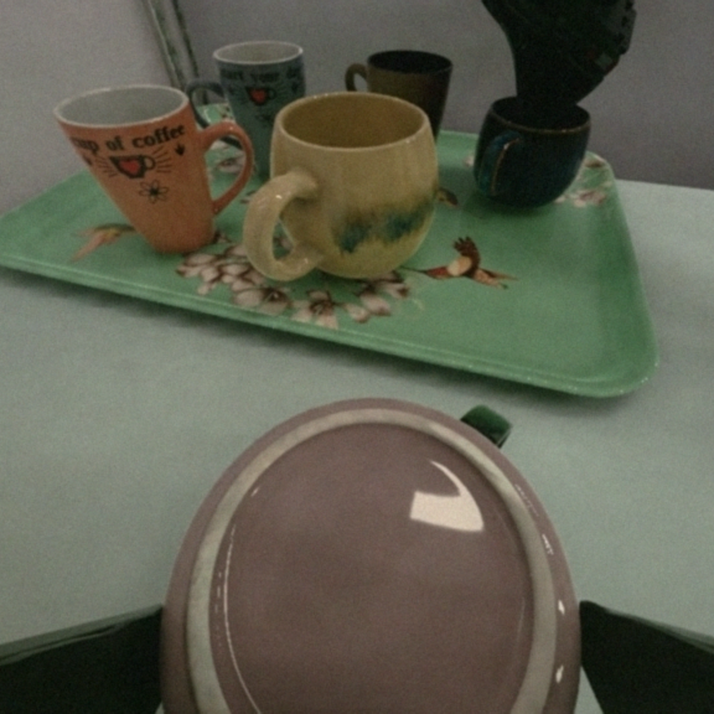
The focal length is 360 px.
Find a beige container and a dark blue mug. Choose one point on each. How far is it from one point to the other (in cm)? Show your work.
Beige container: pixel (376, 167), depth ≈ 18.0 cm
Dark blue mug: pixel (524, 181), depth ≈ 28.2 cm
Gap across the image ≈ 12.1 cm
Depth gap = 28.2 - 18.0 = 10.2 cm
Straight-line distance = √(gap across the image² + depth gap²) = √(12.1² + 10.2²) = 15.8 cm
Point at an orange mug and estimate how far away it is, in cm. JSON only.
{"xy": [156, 151], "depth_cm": 20.6}
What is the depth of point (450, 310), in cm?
23.5
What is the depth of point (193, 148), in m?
0.224
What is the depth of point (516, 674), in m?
0.063
